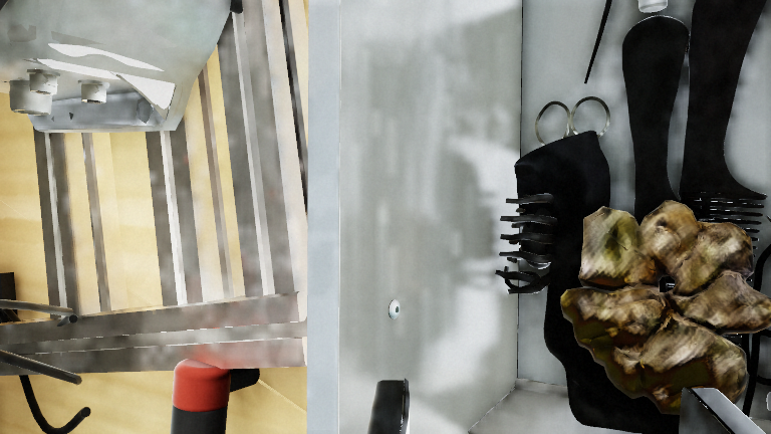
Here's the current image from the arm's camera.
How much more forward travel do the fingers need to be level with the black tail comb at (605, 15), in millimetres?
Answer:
274mm
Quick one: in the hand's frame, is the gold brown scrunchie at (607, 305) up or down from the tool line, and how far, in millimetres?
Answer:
down: 35mm
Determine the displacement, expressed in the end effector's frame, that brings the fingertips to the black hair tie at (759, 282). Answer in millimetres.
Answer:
right: 152mm, down: 27mm and forward: 203mm
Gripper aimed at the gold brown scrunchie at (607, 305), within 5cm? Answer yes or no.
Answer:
no
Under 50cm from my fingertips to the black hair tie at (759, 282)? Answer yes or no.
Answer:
yes
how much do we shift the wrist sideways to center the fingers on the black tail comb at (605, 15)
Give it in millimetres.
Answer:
right: 82mm
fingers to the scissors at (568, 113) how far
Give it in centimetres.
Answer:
29.1cm
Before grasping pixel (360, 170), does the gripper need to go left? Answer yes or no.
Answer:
yes
